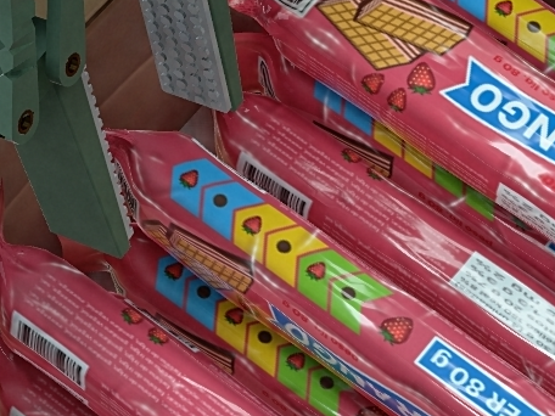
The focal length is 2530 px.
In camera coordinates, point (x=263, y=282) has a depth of 30.9 in.
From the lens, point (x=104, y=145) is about 25.0 in away.
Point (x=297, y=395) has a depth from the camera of 31.7 in.
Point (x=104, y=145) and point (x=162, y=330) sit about 7.5 in from each other.
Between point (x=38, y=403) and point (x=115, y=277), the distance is 2.2 in.
